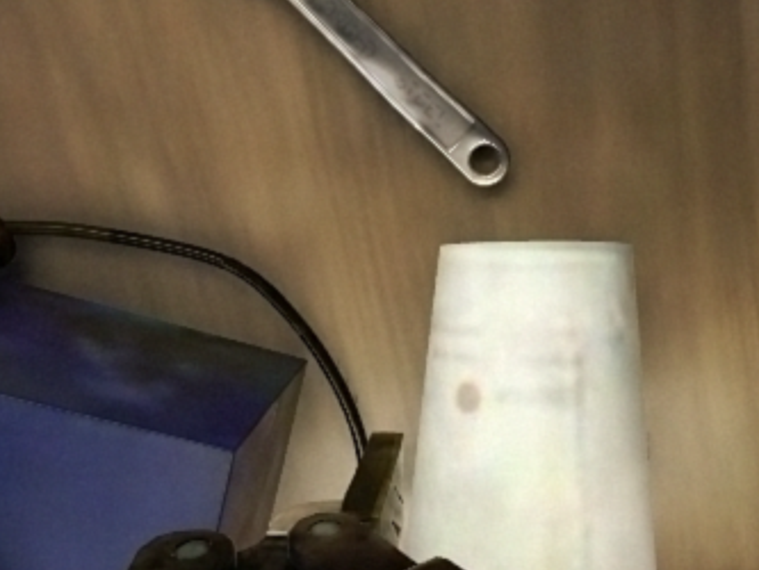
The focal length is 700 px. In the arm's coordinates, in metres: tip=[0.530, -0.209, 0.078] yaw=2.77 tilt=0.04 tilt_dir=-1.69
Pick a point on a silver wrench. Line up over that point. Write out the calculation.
Silver wrench: at (361, 37)
Going straight down, the gripper lands at: (570, 424)
Error right in the picture ≈ -0.064 m
Error up in the picture ≈ 0.105 m
Picture right, in the arm's axes = (cos(yaw), sin(yaw)) = (cos(2.77), sin(2.77)) = (-0.932, 0.363)
Picture up, in the arm's axes = (-sin(yaw), cos(yaw)) = (-0.363, -0.932)
Move = error right × picture right + error up × picture up = -0.064 × (-0.932, 0.363) + 0.105 × (-0.363, -0.932) = (0.022, -0.121) m
New position = tip + move = (0.530, -0.209) + (0.022, -0.121) = (0.552, -0.330) m
Distance to move = √(0.022² + (-0.121)²) = 0.123 m
Lined up before the move (within 0.02 m)? 0.123 ≥ 0.02, so no
